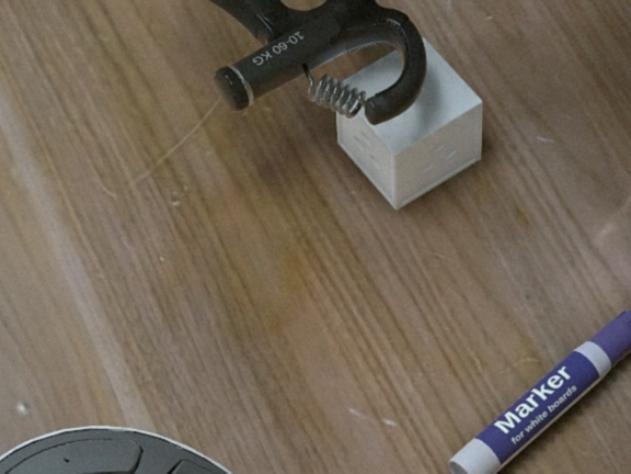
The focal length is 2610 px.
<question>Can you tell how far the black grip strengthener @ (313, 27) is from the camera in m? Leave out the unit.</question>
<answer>1.25</answer>
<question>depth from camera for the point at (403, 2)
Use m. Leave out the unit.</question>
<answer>1.39</answer>
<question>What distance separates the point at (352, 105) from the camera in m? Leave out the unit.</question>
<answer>1.25</answer>
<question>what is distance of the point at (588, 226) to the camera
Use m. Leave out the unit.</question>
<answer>1.31</answer>
